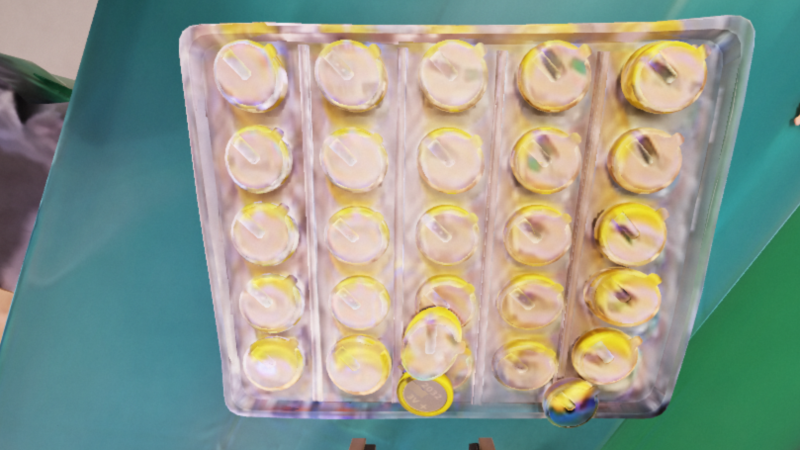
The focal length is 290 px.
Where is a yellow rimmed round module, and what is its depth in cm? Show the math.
Location: (410, 397)
Edge pixels: (397, 387), (452, 399)
Span in the image = sqrt((452 - 397)^2 + (399 - 387)^2) = 56 px
Real span ≈ 2.1 cm
Depth = focal length * real span / span in the image = 290 * 2.1 / 56 = 10.9 cm
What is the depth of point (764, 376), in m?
0.188
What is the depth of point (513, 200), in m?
0.100
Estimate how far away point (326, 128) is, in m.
0.097
